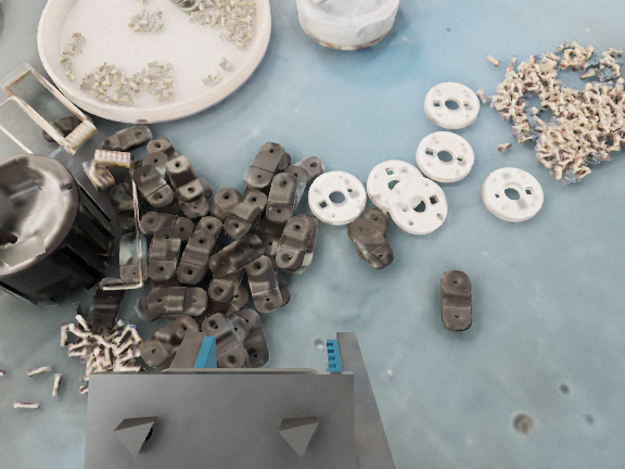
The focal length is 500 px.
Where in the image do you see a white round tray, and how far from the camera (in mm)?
(192, 45), 258 mm

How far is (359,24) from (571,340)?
0.548 ft

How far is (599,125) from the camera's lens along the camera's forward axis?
23.6 centimetres

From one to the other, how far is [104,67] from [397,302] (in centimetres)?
18.4

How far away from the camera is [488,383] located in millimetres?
193

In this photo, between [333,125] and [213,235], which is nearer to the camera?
[213,235]

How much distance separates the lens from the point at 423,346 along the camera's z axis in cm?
19.9

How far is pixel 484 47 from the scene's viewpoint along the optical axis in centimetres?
25.9

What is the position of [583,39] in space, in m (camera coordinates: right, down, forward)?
(0.138, -0.099, 0.261)

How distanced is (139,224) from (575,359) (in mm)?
185

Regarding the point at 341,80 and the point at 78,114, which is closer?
the point at 78,114

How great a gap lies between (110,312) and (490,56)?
0.214 m

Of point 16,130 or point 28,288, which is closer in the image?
point 28,288

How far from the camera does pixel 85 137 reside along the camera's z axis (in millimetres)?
226

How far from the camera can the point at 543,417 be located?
0.617 feet

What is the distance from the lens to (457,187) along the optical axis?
22.7 cm

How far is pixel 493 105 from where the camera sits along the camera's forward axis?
24.1 cm

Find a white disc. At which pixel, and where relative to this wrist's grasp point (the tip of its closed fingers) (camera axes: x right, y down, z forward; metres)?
[524,180], offset (0.106, -0.065, 0.068)

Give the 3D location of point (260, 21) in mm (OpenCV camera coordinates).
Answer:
(-27, -110, 259)
